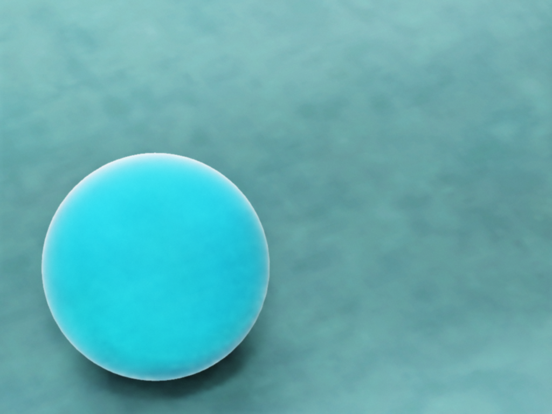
How wide does the blue ball measure? Around 63 mm
